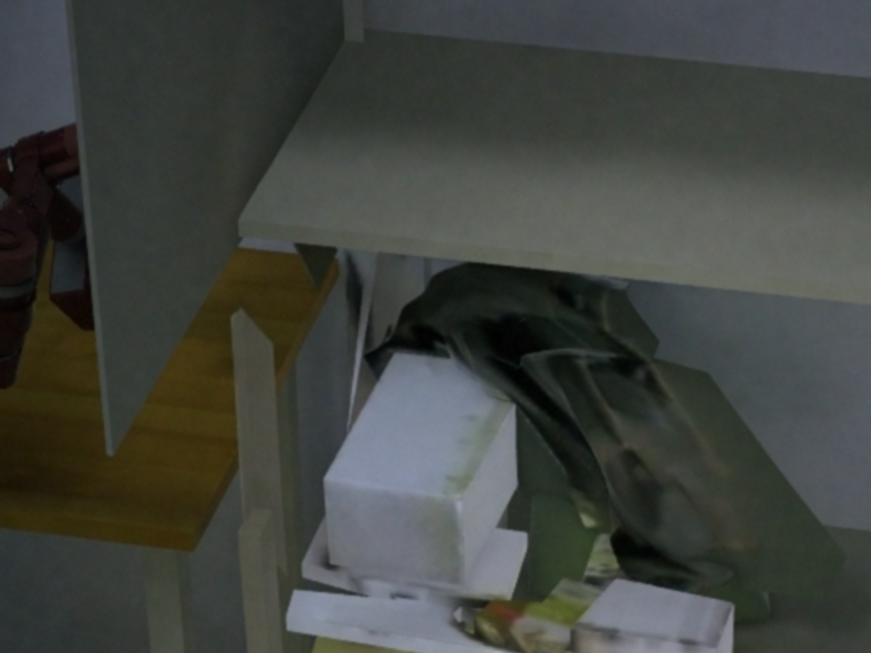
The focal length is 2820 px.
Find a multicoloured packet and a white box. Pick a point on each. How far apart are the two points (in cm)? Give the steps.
Multicoloured packet: pixel (543, 636), depth ≈ 315.4 cm
White box: pixel (421, 504), depth ≈ 318.4 cm
Gap across the image ≈ 20.1 cm
Depth gap = 318.4 - 315.4 = 3.0 cm
Distance = √(gap across the image² + depth gap²) = √(20.1² + 3.0²) = 20.3 cm
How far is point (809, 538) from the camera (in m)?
3.23
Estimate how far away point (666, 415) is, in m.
3.27
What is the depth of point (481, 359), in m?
3.31
